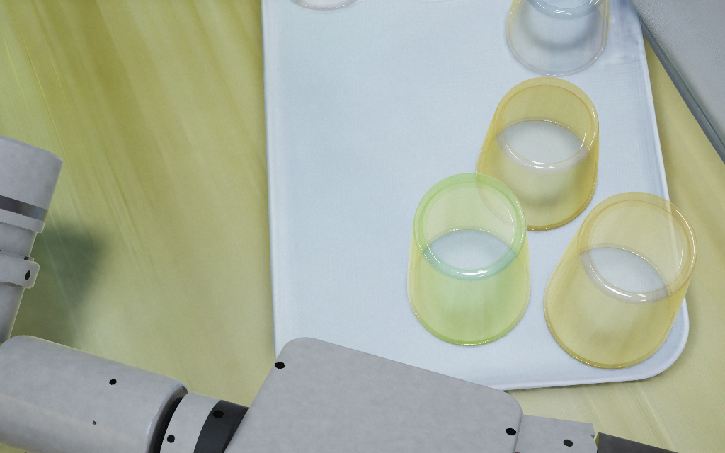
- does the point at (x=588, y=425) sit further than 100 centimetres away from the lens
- No
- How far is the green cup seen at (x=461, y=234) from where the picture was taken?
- 53.6 centimetres
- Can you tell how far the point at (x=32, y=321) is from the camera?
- 69.6 centimetres
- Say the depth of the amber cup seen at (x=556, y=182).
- 60.6 centimetres
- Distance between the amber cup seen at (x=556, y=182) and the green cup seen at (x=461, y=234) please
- 10.0 centimetres
